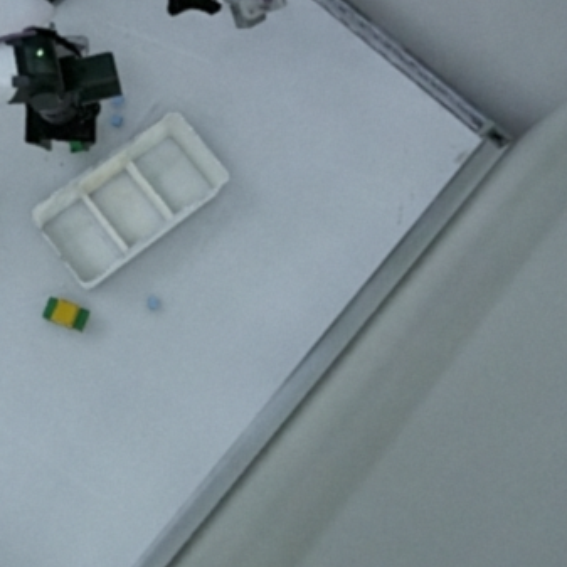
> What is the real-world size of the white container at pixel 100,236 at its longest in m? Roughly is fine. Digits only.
0.3
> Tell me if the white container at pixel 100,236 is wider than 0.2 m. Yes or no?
No
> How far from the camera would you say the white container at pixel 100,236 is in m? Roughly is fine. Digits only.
1.3
